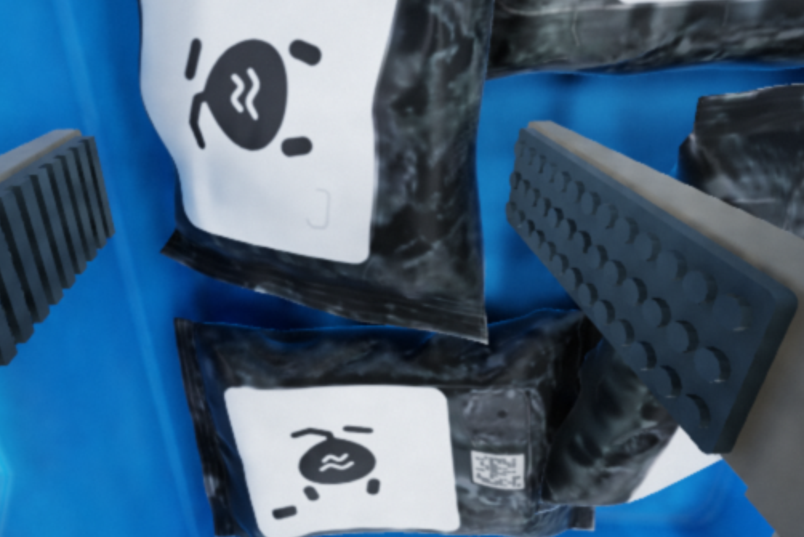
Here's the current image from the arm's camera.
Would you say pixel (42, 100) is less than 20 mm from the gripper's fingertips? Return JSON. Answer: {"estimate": false}
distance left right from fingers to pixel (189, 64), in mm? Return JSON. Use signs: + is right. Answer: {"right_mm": -25}
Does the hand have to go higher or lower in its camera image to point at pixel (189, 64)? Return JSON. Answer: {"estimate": "up"}
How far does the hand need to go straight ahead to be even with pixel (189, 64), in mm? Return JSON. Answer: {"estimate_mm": 9}
